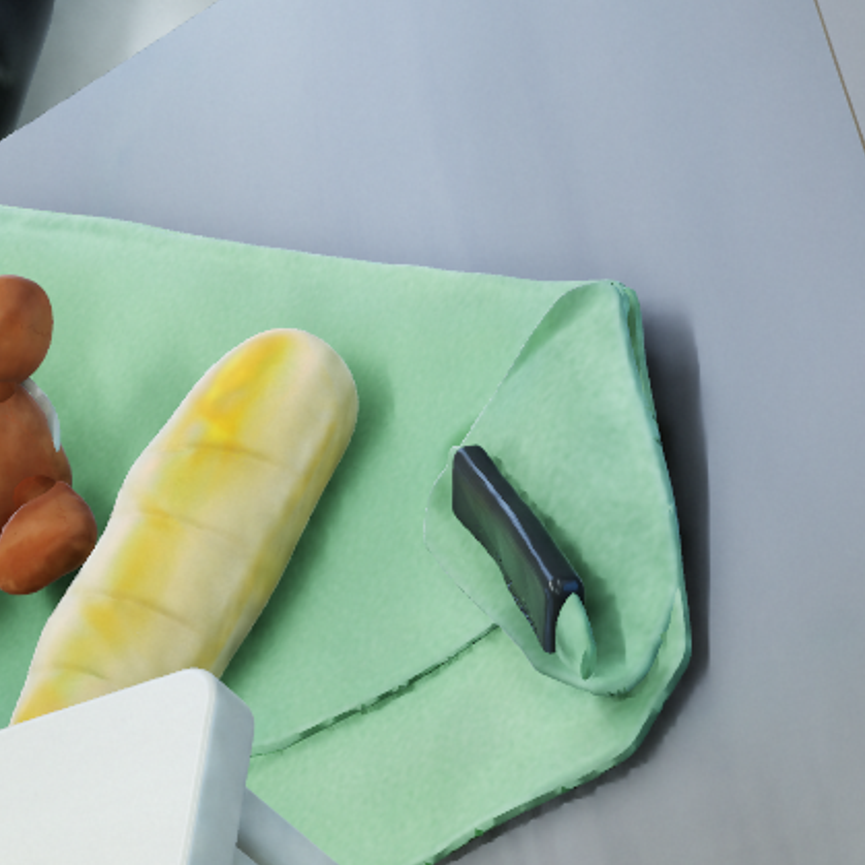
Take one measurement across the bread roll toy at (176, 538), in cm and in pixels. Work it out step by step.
Real span ≈ 3.2 cm
Edge pixels: (115, 505), (272, 590)
Apparent span = √((272 − 115)² + (590 − 505)²) = 179 px
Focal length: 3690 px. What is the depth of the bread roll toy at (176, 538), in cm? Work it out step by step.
Depth = focal length × real span / apparent span = 3690 × 3.2 / 179 = 66.0 cm
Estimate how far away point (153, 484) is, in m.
0.660
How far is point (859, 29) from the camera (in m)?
0.465
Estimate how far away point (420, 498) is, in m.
0.656
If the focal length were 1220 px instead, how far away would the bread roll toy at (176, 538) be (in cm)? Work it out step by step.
Depth = focal length × real span / apparent span = 1220 × 3.2 / 179 = 21.8 cm
